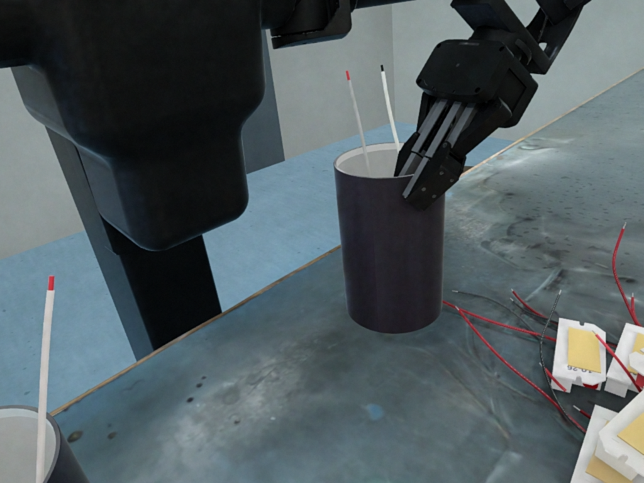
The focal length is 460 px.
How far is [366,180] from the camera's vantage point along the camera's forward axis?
39.6cm

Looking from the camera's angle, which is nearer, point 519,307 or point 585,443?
point 585,443

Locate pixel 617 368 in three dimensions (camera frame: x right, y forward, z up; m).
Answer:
(0.271, 0.426, -0.116)

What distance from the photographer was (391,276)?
435 millimetres

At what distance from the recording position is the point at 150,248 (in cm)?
60.1

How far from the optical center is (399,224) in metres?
0.409

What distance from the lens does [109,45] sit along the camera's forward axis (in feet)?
1.470

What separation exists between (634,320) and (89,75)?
23.48 inches

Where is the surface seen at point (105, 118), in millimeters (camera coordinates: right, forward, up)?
(-220, 471, 125)

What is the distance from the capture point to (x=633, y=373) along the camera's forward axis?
419mm

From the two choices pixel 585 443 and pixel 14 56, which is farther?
pixel 14 56

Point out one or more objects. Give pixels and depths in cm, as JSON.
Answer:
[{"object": "lamp housing", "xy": [387, 277], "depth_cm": 43.7}]

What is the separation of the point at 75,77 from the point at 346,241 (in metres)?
0.305

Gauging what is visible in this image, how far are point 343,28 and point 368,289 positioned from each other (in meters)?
0.394

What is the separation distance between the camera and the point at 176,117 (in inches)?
20.63

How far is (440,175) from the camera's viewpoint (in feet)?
1.239

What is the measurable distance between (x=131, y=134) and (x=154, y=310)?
0.404 m

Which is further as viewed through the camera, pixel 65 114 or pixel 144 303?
pixel 144 303
